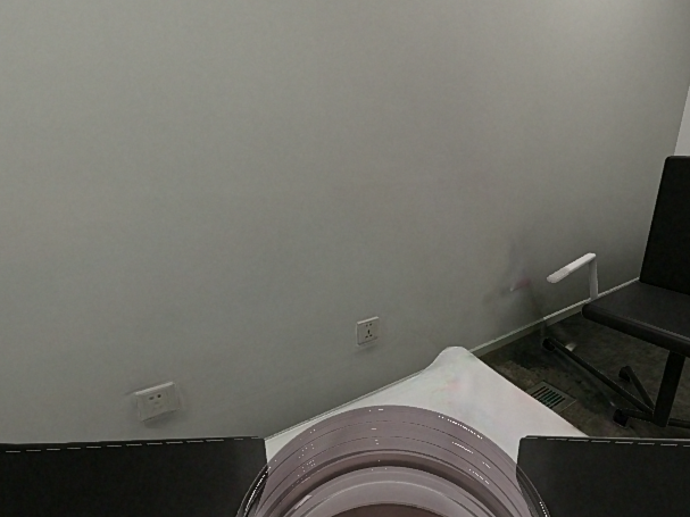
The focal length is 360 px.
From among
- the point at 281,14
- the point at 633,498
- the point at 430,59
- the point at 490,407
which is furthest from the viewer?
the point at 430,59

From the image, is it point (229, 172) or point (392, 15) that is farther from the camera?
point (392, 15)

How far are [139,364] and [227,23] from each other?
2.872 feet

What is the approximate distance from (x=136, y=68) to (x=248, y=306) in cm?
63.4

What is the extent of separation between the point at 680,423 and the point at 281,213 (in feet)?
4.822

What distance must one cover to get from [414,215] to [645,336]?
0.799 meters

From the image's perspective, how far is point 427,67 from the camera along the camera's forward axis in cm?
116.0

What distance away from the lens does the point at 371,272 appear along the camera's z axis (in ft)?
4.145

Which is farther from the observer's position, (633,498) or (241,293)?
(241,293)

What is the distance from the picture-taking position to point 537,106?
4.774 ft

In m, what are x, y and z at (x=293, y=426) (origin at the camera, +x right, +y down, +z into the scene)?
(-0.160, 0.579, 1.271)

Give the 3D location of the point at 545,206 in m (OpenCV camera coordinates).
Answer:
(1.007, -0.259, 1.658)

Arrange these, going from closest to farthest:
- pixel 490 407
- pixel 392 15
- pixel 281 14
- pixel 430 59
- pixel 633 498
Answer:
1. pixel 633 498
2. pixel 490 407
3. pixel 281 14
4. pixel 392 15
5. pixel 430 59

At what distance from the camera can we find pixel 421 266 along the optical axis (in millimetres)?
1369

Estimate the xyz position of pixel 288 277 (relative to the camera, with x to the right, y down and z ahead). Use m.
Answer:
(-0.159, 0.059, 1.123)

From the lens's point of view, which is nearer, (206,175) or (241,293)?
(206,175)

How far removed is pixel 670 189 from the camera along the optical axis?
1.117 metres

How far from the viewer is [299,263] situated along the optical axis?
3.700 ft

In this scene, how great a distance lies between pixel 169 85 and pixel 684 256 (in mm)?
1647

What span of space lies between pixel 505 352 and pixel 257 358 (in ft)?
4.005

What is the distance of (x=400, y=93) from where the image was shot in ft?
3.736

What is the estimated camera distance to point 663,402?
106.3 centimetres

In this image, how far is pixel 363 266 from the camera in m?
1.242
